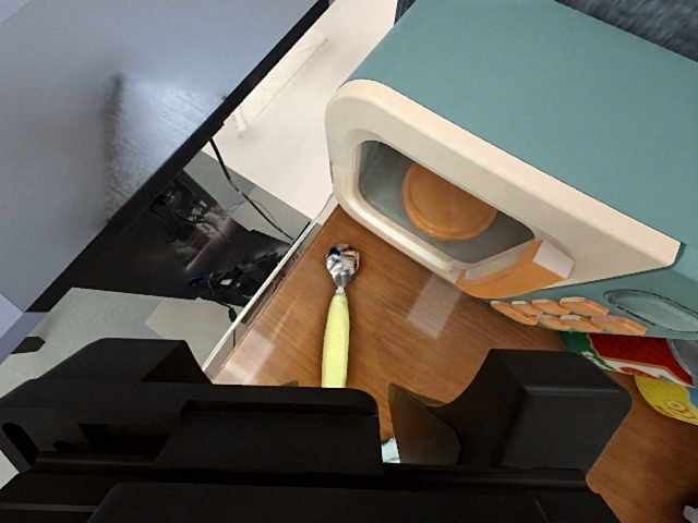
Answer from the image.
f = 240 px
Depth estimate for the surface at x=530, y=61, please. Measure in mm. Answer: 113 mm, roughly.
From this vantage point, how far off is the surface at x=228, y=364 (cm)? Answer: That's 22.6 cm.
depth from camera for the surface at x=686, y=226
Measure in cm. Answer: The depth is 9.5 cm.
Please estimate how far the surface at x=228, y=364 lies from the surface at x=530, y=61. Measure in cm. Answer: Somewhere around 29.8 cm.
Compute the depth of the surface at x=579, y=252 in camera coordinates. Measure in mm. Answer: Roughly 111 mm from the viewpoint.
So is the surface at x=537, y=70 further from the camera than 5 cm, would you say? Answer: Yes.
